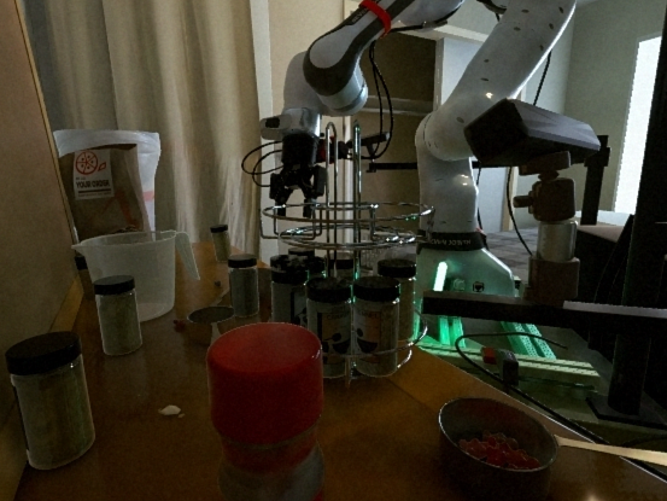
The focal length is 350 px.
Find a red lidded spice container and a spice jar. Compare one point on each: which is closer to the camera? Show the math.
Red lidded spice container: pixel (294, 497), depth ≈ 15.2 cm
Spice jar: pixel (45, 398), depth ≈ 24.4 cm
Comparison: 15.2 < 24.4
Closer to the camera: red lidded spice container
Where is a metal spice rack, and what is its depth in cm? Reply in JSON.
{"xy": [335, 244], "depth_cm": 33.0}
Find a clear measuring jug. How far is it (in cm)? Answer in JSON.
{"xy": [156, 263], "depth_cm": 50.8}
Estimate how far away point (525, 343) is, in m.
0.560
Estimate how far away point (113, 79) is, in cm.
132.7
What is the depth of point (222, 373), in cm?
14.0
